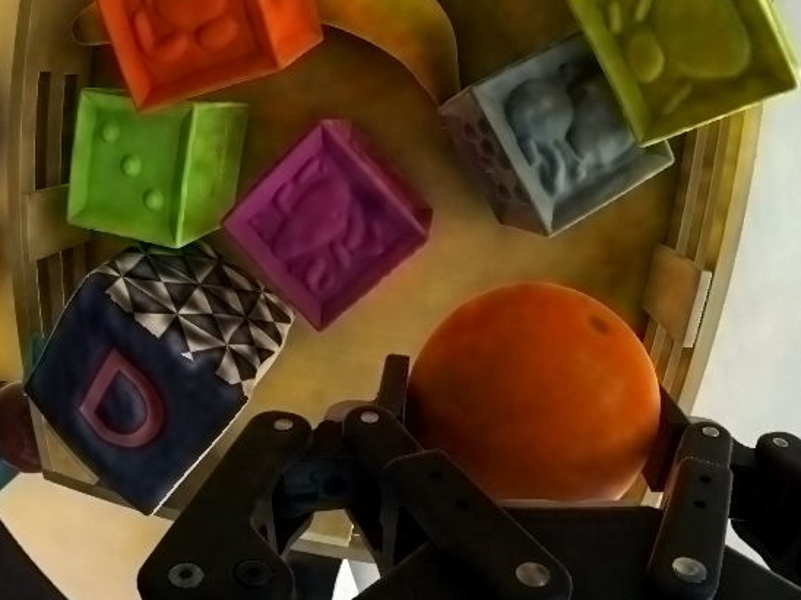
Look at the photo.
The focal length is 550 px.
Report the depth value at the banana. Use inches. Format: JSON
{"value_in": 7.4}
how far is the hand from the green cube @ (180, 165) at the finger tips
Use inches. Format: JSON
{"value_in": 5.5}
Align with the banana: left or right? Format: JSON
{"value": "left"}
